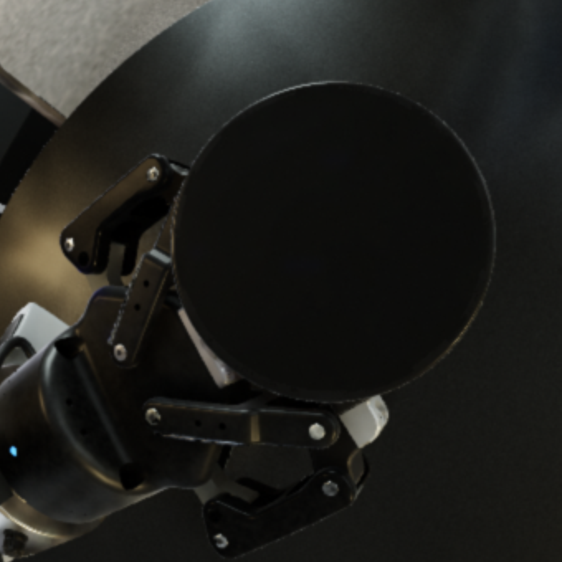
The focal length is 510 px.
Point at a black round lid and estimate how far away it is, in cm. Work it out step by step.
Location: (298, 227)
Opposite edges: (218, 357), (447, 127)
Span in the image = √((447 − 218)² + (357 − 127)²) = 325 px
True span ≈ 8.0 cm
Depth = focal length × true span / span in the image = 510 × 8.0 / 325 = 12.6 cm
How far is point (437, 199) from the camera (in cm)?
11.8
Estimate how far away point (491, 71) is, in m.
0.381
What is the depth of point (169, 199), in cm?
17.7
